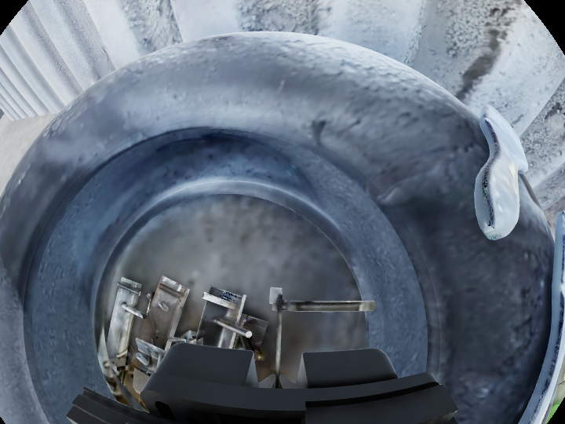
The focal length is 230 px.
The axial distance from the jaws to the metal bracket seen at (x=120, y=326) is 5 inches.
Horizontally, the metal bracket seen at (x=120, y=326) is offset from the gripper to the left.
